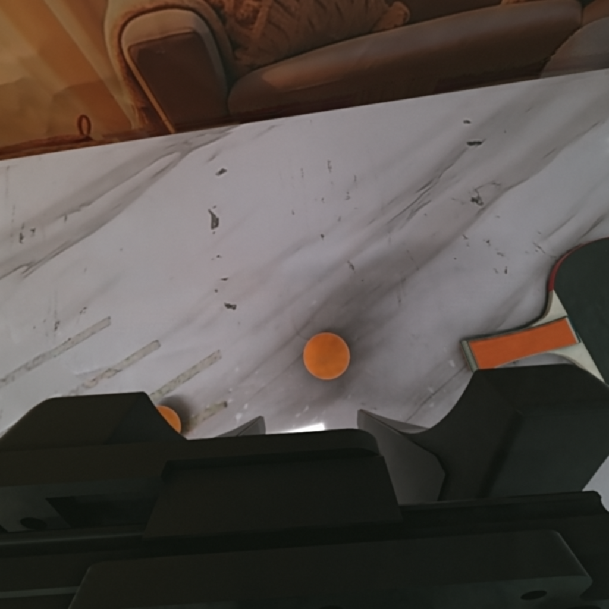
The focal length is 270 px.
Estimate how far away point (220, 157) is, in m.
0.306
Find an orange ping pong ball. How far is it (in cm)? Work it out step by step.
Pixel: (332, 357)
Edge pixels: (303, 356), (349, 356)
Span in pixels = 349 - 303 = 46 px
True span ≈ 3.9 cm
Depth = focal length · true span / span in pixels = 270 · 3.9 / 46 = 22.9 cm
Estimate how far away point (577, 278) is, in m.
0.257
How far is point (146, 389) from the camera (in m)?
0.255
